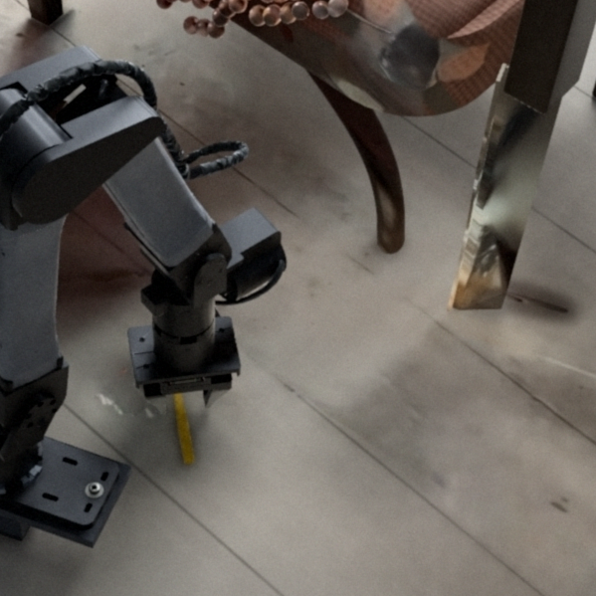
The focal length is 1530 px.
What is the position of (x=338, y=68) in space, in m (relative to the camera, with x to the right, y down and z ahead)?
(0.038, -0.216, 1.437)

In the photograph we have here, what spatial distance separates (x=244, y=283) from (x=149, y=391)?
0.152m

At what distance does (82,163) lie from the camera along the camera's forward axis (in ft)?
3.565

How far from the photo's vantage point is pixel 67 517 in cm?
134.0

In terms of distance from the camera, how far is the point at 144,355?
1.447 metres

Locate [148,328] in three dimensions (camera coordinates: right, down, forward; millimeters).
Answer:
(-142, 30, 1466)

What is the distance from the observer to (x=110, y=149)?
3.602 ft

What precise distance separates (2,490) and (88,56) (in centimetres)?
41.6

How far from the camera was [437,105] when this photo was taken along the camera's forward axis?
1.436m

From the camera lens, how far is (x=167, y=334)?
4.584 ft

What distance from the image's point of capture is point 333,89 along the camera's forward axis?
4.924ft

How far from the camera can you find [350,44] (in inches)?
55.28

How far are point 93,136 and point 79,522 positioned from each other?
0.404 metres

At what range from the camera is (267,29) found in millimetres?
1477

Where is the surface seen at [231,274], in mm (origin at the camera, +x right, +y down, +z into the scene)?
(-60, -22, 1382)
